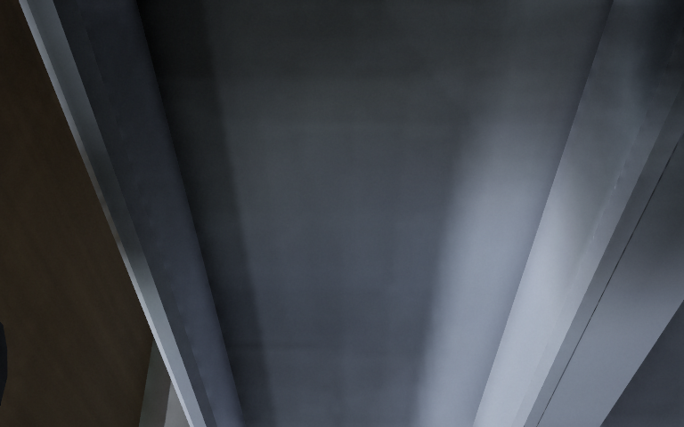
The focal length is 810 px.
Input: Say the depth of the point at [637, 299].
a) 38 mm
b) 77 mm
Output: b
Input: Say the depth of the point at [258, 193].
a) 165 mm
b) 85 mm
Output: b
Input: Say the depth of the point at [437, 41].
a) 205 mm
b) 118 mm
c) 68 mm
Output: c
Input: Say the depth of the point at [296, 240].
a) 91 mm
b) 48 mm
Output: a
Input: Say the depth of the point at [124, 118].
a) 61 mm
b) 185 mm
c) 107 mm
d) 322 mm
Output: a
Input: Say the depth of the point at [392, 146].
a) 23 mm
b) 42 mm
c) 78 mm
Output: c
